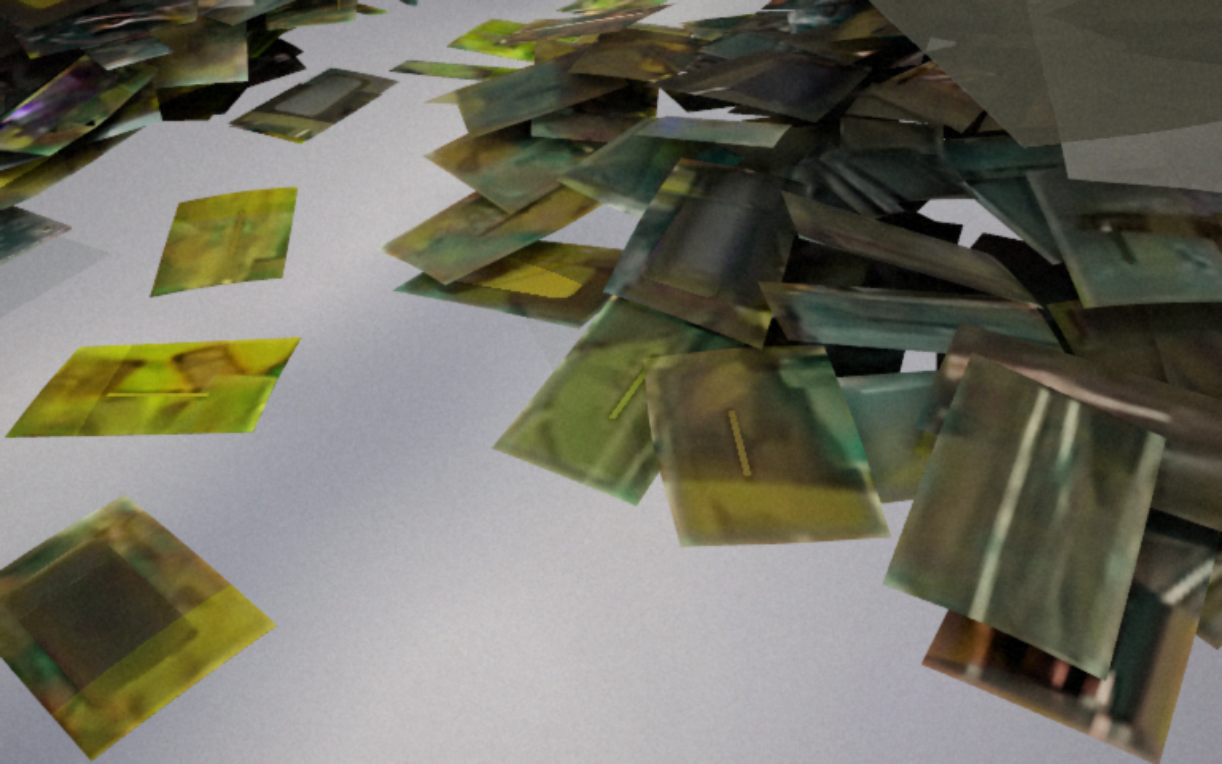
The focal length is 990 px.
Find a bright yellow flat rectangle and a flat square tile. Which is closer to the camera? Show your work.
Bright yellow flat rectangle: pixel (171, 397), depth ≈ 17.3 cm
Flat square tile: pixel (123, 576), depth ≈ 14.1 cm
Comparison: 14.1 < 17.3
Closer to the camera: flat square tile
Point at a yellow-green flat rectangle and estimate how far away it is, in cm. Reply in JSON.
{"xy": [226, 239], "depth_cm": 21.6}
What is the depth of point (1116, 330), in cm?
16.1
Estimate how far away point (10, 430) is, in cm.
16.9
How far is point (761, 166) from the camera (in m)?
0.218
